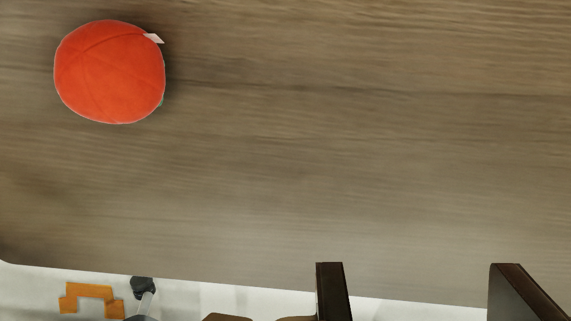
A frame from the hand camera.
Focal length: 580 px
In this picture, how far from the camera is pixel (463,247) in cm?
It's about 37.4 cm away.

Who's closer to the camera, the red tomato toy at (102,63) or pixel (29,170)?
Pretty sure it's the red tomato toy at (102,63).

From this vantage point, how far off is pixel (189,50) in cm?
Approximately 31.3 cm.

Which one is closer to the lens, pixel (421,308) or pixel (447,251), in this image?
It looks like pixel (447,251) is nearer.

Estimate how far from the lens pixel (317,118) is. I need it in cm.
Depth: 33.1 cm.

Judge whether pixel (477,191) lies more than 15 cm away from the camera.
Yes

